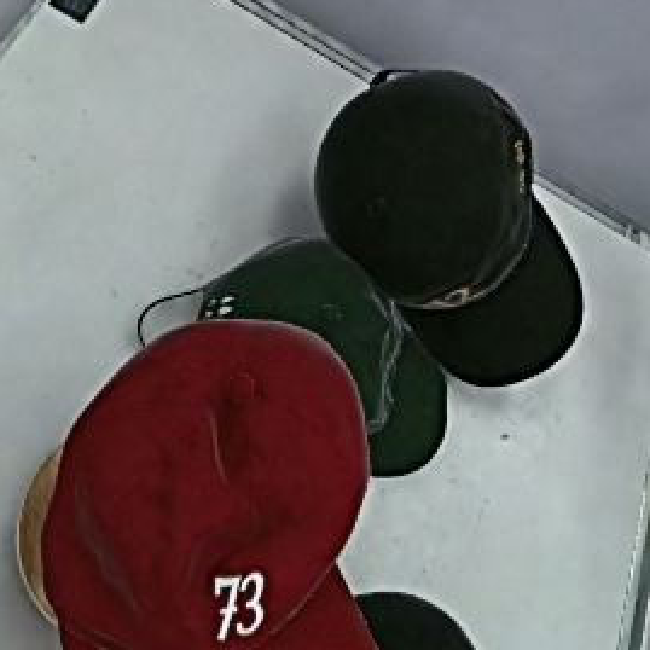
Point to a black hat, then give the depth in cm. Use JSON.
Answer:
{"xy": [479, 259], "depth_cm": 66.4}

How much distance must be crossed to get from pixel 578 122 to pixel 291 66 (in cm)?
31.0

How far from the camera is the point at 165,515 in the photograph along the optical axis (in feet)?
1.483

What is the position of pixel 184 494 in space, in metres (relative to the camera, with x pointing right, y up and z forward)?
(-0.069, -0.081, 0.453)

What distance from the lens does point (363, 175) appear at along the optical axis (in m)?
0.642

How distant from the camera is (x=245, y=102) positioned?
32.40 inches

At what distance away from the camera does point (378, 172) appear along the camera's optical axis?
0.637 m

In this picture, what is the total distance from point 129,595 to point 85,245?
346 millimetres

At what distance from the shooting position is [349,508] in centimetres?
49.1

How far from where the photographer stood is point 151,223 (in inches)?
29.64

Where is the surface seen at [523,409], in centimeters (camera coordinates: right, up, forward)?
(18.2, -7.4, 85.1)

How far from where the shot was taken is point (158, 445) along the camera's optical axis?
0.463 metres

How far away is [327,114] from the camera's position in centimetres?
85.7

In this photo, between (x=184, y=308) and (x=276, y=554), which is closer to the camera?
(x=276, y=554)

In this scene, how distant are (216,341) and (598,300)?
544 millimetres

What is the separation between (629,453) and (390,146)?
0.427 meters
